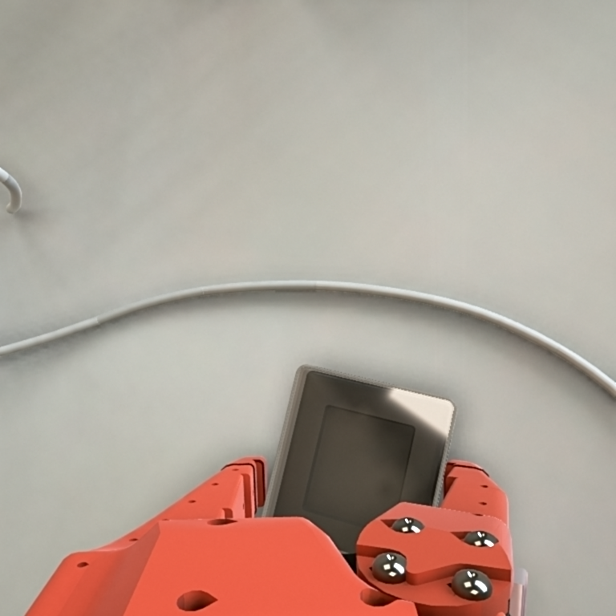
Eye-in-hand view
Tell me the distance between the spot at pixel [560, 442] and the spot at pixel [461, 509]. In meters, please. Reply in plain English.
0.064 meters
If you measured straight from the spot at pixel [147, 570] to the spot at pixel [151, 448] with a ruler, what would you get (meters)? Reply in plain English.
It comes to 0.126 meters.
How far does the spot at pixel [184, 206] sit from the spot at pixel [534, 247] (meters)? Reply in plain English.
~0.113 meters
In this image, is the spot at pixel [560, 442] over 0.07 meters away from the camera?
yes
